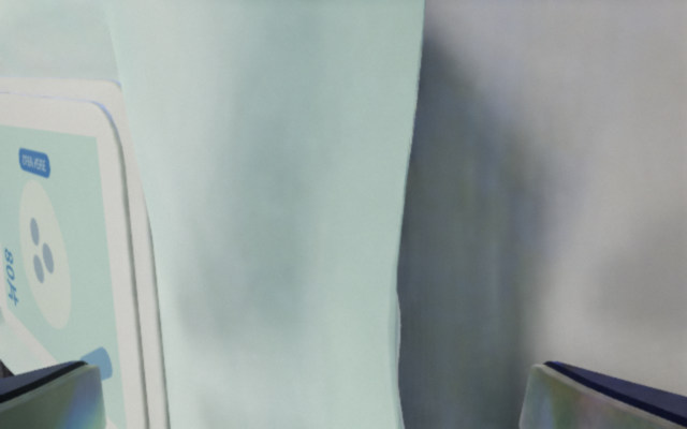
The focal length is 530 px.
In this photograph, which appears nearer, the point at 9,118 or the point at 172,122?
the point at 172,122

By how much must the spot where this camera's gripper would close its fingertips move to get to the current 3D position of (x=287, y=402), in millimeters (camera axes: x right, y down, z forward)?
(-5, 1, 3)

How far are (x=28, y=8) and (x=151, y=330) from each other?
0.056 m

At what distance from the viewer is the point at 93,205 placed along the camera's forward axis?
3.75 inches

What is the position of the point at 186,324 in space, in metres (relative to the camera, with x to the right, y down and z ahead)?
(-0.023, 0.016, 0.075)

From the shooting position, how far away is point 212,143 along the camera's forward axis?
0.063 meters

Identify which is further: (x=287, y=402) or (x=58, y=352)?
(x=58, y=352)

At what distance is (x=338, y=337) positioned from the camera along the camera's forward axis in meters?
0.066

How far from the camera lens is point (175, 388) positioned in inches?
3.32

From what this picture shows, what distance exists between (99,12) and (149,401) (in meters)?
0.065

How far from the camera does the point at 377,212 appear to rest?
60 mm

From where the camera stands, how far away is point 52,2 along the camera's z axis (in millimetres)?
76

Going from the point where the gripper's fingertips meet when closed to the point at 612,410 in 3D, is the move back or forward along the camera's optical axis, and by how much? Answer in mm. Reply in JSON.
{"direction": "back", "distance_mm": 21}

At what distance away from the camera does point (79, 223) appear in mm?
102

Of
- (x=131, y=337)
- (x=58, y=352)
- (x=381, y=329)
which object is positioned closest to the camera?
(x=381, y=329)

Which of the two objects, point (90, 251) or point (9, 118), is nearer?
point (90, 251)

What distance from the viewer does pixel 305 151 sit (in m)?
0.062

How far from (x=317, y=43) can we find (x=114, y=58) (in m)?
0.038

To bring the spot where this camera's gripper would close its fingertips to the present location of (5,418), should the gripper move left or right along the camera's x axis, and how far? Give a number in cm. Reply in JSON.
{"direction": "left", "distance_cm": 2.8}

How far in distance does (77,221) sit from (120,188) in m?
0.024

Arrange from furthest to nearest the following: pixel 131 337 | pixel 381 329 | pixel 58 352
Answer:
pixel 58 352 → pixel 131 337 → pixel 381 329

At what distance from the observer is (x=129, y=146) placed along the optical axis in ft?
0.273

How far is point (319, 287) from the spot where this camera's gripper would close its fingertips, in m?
0.015

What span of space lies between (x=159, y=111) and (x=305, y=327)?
0.033 m

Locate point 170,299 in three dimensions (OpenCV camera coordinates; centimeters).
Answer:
(-2.5, 1.2, 7.6)

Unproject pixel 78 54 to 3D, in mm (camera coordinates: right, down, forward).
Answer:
(-44, -26, 87)

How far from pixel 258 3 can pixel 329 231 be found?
1.06 inches
